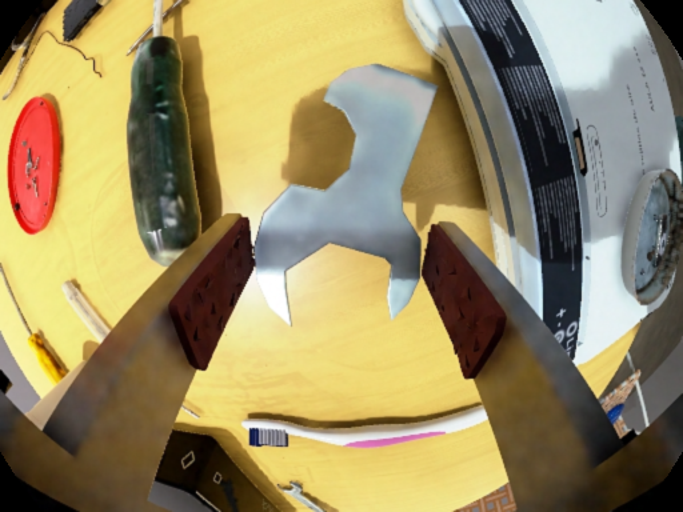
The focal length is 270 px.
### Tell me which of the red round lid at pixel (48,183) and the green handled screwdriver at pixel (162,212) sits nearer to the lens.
the green handled screwdriver

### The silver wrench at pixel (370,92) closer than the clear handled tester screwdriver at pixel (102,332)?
yes

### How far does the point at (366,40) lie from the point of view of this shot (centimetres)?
10.0 centimetres

